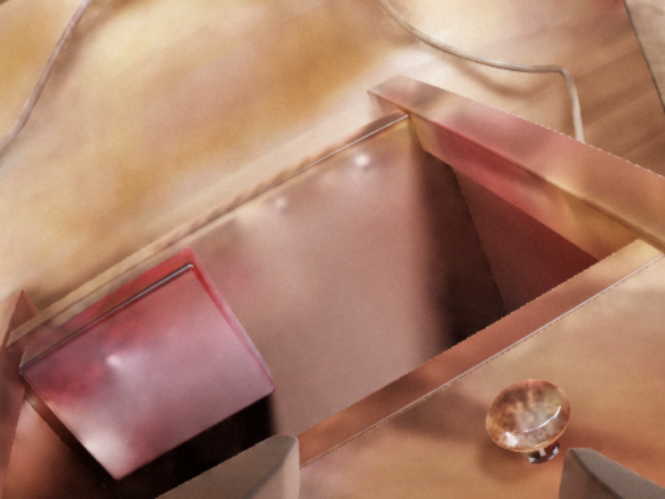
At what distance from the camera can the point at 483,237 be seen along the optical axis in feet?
1.864

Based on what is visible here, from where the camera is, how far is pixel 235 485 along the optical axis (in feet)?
0.265

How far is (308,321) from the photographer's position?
1.863 ft

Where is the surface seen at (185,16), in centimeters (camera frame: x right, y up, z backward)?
(-13.1, 20.5, -55.4)

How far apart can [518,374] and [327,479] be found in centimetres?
7.8

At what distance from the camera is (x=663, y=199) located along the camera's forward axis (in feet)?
0.889

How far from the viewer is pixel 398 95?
1.843ft

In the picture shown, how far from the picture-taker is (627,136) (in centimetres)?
71.0

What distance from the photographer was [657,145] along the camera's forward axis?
0.725 m

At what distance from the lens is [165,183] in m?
0.604

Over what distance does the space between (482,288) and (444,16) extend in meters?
0.265

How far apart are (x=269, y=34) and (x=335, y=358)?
0.973 ft

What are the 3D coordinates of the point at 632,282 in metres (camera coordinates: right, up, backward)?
(0.116, -0.011, -0.239)

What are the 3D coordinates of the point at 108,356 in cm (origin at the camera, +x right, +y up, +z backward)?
(-17.3, -7.8, -48.8)

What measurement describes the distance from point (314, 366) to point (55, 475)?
0.806ft

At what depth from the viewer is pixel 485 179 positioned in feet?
1.396
